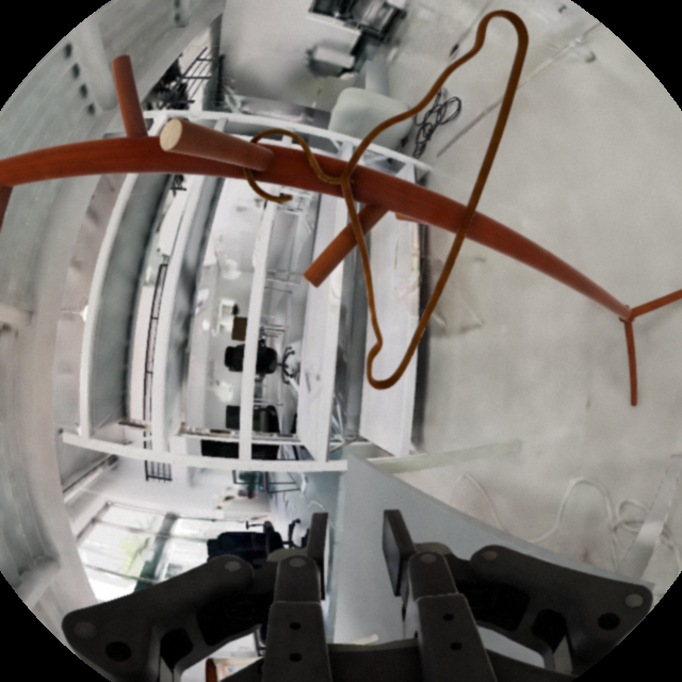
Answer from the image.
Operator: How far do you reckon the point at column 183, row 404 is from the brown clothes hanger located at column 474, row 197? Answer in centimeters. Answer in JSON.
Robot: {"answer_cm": 188.8}
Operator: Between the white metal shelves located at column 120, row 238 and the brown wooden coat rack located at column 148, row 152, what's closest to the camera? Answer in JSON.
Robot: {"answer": "brown wooden coat rack"}
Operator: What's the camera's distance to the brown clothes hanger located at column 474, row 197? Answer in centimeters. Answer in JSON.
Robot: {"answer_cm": 19.8}
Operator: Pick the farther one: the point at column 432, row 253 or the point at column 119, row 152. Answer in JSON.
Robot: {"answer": "point at column 432, row 253"}
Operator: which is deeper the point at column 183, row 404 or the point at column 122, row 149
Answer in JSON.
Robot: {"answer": "point at column 183, row 404"}
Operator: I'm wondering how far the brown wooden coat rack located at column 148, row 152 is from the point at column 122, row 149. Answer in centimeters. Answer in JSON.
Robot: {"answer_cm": 2.6}
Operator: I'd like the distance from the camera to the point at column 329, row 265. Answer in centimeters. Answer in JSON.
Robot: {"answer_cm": 23.3}
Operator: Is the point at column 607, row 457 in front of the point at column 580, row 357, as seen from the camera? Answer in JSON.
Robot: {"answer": true}
